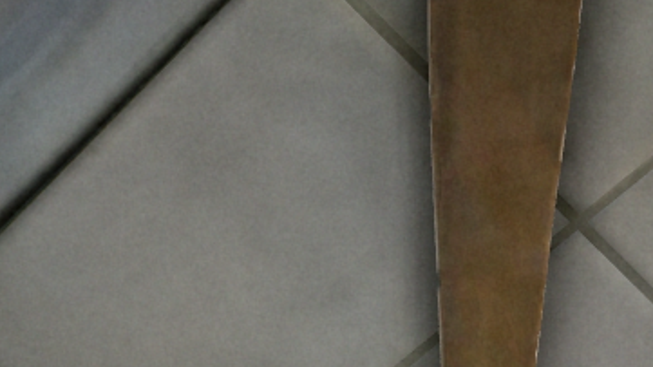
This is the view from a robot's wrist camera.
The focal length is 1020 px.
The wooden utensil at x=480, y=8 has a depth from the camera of 17.6 cm.
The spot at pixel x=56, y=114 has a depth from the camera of 19.8 cm.
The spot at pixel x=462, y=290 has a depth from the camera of 20.1 cm.
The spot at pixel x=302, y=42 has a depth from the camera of 18.8 cm.
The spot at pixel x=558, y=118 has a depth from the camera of 18.5 cm.
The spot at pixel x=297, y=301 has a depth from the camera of 21.3 cm.
